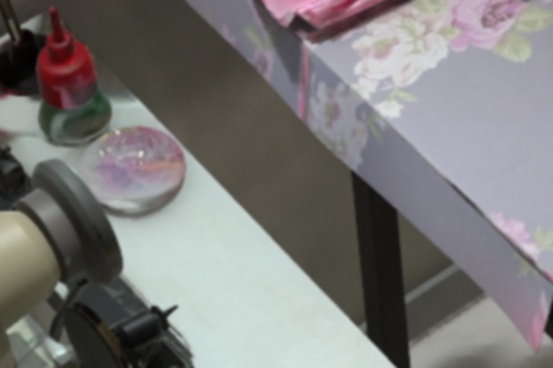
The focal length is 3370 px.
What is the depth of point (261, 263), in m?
2.70
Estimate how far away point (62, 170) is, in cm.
250.2
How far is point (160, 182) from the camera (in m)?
2.73
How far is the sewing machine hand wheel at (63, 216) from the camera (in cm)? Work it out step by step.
Real span ~ 10.3 cm
Opposite edges: (34, 168), (105, 285)
Apparent span = sqrt((105 - 34)**2 + (285 - 168)**2) = 137 px
Distance from the camera = focal length * real span / apparent span = 3370 * 10.3 / 137 = 253.4 cm
